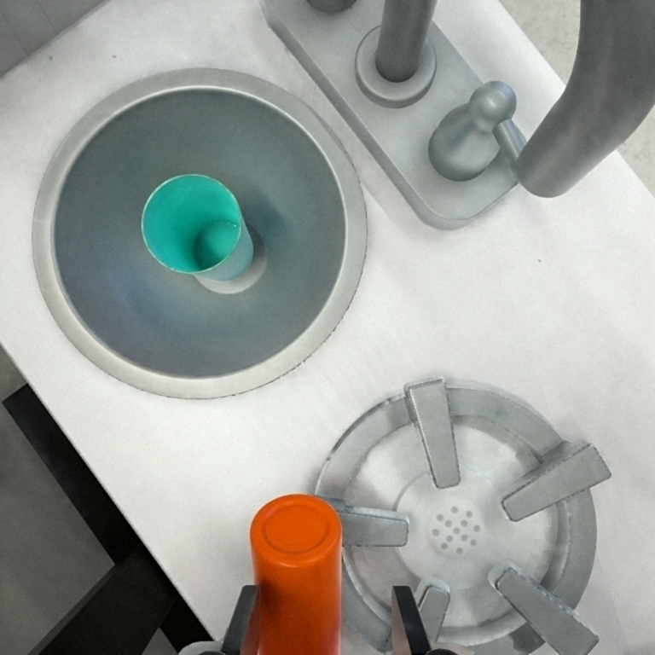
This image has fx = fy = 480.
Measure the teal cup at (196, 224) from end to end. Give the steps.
True size ≈ 5.5 cm
Opposite edges: (142, 213), (249, 235)
Size in the image = √((249 - 142)² + (235 - 213)²) = 109 px
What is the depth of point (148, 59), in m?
0.24
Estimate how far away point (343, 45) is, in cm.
22.8
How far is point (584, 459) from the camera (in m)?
0.21
